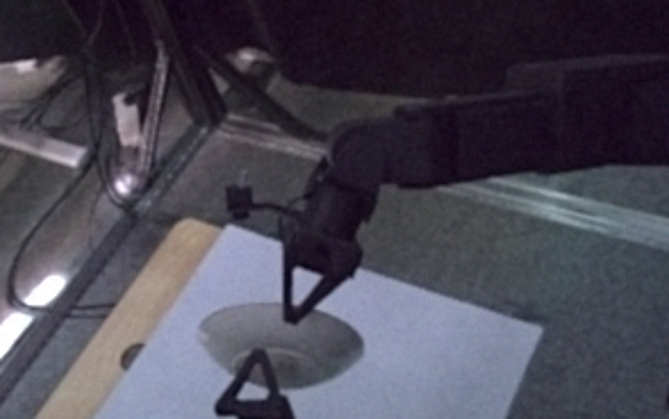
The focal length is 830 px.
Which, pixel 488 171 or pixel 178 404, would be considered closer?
pixel 488 171

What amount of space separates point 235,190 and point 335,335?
0.184 meters

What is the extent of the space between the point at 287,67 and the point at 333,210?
1699mm

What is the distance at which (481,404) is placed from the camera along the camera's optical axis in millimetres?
1046

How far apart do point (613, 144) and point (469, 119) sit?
166 millimetres

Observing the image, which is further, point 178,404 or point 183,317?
point 183,317

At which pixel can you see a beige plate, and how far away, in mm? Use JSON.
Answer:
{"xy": [331, 342], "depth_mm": 844}

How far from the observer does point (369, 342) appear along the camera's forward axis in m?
1.129

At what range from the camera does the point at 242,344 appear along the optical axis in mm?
842

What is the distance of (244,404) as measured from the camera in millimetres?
767

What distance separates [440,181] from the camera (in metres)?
0.795

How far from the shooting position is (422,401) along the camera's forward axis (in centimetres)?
106.2

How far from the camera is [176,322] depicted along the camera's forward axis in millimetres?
1209

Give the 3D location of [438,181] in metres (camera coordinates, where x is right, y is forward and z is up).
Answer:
(0.096, 0.794, 0.026)

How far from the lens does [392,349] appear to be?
3.663ft

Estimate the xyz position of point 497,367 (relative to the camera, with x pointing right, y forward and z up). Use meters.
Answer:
(0.203, 1.073, -0.200)

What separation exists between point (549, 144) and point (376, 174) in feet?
0.618

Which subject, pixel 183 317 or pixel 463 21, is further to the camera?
pixel 463 21
